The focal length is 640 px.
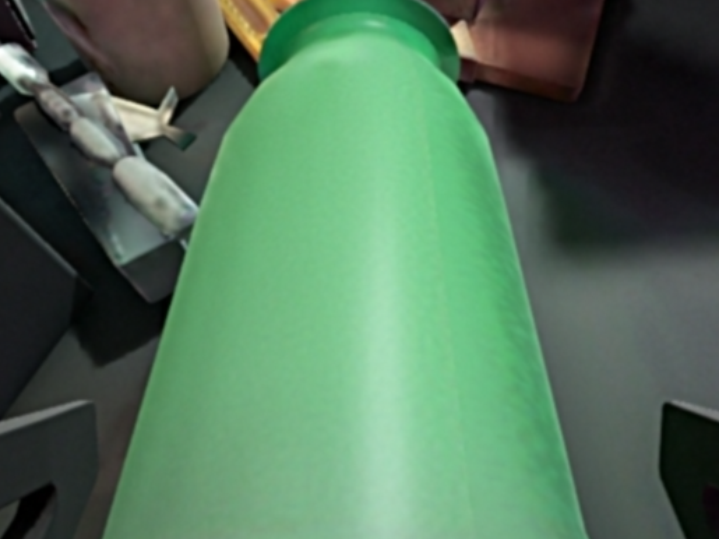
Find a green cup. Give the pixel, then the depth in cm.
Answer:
[289,373], 9.4 cm

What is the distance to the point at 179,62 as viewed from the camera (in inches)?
7.80

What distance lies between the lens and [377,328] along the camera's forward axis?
0.097 meters

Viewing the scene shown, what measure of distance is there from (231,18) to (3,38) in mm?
77

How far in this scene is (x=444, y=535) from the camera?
0.273ft

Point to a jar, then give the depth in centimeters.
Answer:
[150, 49], 18.7 centimeters

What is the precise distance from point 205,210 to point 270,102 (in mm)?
26

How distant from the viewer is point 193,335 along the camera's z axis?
0.352 ft

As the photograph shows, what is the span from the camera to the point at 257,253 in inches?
4.25

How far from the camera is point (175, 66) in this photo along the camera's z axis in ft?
0.652

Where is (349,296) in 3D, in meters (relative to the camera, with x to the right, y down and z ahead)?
(-0.001, 0.003, 0.099)

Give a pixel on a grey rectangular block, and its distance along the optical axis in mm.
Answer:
(143,266), 164 mm

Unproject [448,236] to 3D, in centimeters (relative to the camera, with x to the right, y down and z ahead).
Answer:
(1.5, -0.7, 11.0)

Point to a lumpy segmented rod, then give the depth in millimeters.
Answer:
[172,201], 161 millimeters

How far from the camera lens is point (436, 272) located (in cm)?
10.5

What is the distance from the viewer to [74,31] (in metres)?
0.180
